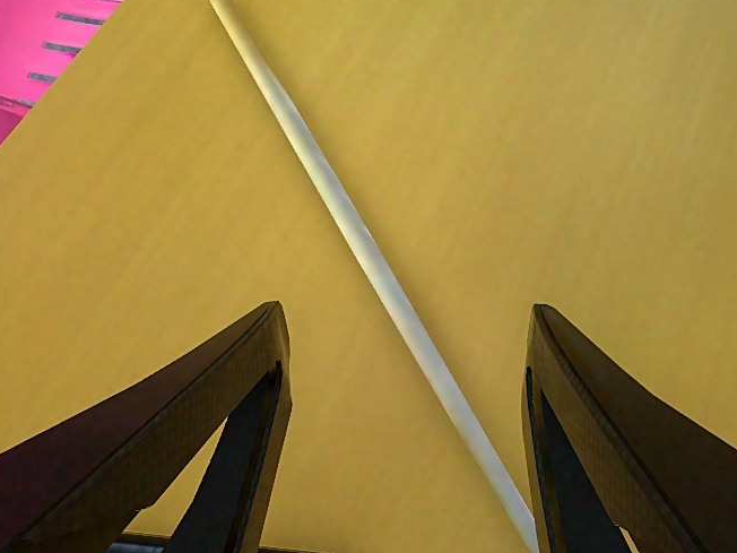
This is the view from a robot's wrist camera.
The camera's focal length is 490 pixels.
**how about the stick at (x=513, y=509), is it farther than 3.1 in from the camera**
Yes

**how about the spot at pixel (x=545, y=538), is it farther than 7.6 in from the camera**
No

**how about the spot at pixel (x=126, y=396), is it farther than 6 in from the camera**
No

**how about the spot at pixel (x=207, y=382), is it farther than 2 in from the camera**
Yes

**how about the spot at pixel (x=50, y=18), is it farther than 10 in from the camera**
Yes

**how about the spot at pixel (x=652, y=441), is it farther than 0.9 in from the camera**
Yes

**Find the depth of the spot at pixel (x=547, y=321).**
3 in

